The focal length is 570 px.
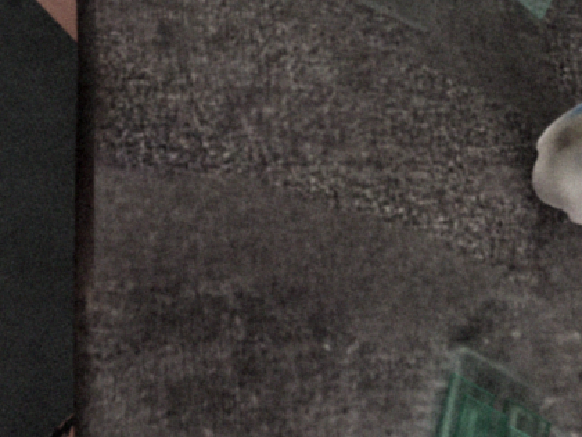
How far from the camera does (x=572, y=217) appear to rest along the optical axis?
0.964 ft

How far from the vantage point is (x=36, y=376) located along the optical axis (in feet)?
1.827

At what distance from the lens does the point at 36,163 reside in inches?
24.08

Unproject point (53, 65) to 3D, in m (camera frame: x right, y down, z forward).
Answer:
(-0.257, -0.164, 0.643)

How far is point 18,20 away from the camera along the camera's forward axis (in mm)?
650

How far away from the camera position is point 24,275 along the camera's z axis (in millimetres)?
580

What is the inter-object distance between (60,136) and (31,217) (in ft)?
0.301

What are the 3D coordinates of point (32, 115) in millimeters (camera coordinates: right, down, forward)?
(-273, -107, 624)

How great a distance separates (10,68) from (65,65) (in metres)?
0.056

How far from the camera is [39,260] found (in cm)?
58.6

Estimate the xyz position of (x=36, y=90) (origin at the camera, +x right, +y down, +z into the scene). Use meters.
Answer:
(-0.271, -0.135, 0.632)

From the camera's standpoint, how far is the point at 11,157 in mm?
609

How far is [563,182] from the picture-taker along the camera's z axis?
280 mm

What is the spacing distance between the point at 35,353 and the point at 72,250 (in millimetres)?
107

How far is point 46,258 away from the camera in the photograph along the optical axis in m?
0.588
